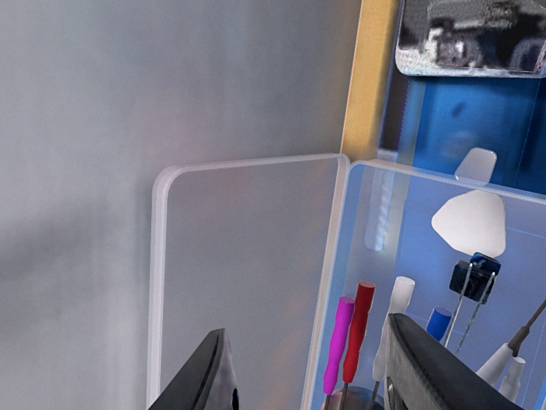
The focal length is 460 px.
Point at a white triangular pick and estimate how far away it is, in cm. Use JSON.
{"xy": [476, 210], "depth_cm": 19.7}
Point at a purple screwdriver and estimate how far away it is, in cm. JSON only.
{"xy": [344, 319], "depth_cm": 23.2}
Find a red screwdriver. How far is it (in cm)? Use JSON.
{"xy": [358, 318], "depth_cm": 22.8}
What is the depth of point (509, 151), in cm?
19.6
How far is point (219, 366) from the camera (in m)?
0.078
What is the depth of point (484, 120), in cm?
19.8
